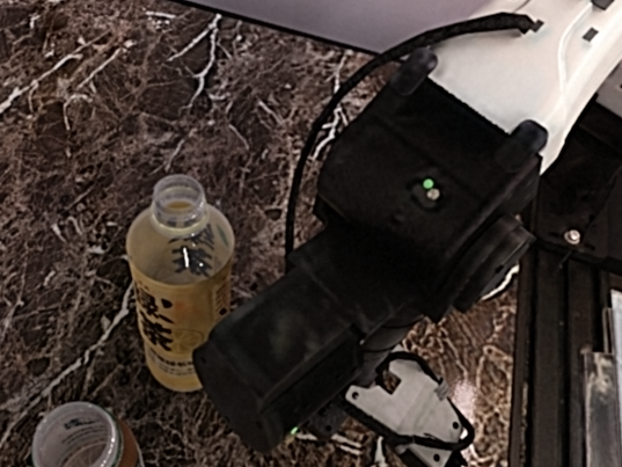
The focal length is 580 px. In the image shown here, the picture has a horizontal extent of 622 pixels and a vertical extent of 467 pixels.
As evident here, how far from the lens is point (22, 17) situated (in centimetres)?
69.2

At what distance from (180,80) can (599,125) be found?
1.438 feet

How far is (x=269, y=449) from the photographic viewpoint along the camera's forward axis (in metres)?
0.251

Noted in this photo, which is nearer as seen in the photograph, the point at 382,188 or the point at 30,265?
the point at 382,188

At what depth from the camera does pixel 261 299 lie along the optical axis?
0.804 feet

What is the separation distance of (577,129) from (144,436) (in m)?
0.485

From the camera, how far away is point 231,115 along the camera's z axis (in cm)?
64.4

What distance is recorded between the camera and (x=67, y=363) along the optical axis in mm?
452

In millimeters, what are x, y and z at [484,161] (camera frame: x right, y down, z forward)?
(64, -27, 218)

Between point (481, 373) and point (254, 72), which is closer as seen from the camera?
point (481, 373)

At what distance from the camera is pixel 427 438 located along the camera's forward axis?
1.176 feet

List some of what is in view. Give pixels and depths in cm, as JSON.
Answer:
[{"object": "yellow tea bottle", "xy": [195, 289], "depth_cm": 32.5}, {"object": "coffee bottle", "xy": [83, 443], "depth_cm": 34.5}]

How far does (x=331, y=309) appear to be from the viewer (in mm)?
247

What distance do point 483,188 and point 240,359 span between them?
11.4cm

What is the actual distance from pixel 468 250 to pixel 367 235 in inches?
1.69

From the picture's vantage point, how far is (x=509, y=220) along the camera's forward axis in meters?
0.228

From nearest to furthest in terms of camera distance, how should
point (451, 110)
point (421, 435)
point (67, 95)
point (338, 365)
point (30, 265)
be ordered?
1. point (451, 110)
2. point (338, 365)
3. point (421, 435)
4. point (30, 265)
5. point (67, 95)

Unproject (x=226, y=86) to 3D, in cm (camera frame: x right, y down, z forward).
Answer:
(-9.9, -17.2, 67.1)
